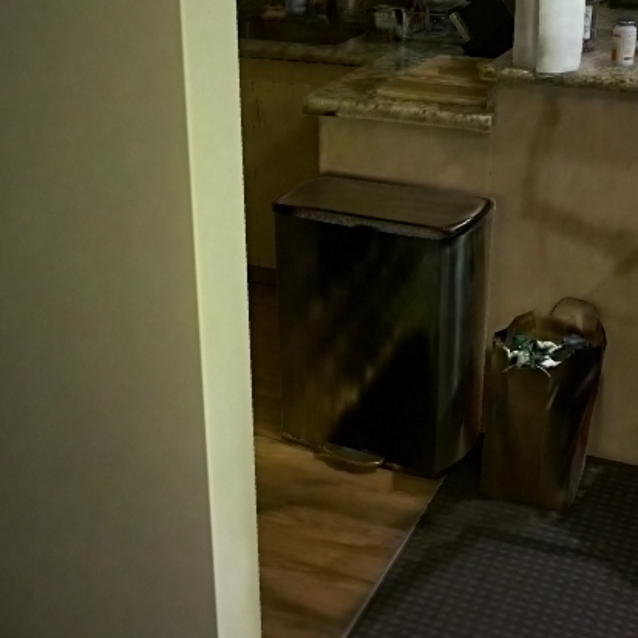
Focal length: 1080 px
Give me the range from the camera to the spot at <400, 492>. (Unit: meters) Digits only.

2.60

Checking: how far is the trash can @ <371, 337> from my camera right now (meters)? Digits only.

2.56

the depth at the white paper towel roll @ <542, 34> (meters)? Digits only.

2.34

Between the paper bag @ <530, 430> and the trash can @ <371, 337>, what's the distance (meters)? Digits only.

0.43

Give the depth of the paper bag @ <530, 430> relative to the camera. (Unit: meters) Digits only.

2.44

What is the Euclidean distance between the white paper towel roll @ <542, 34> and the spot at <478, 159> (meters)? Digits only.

0.34

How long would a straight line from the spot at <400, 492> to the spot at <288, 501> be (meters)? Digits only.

0.27

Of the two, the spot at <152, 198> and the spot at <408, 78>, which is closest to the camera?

spot at <152, 198>

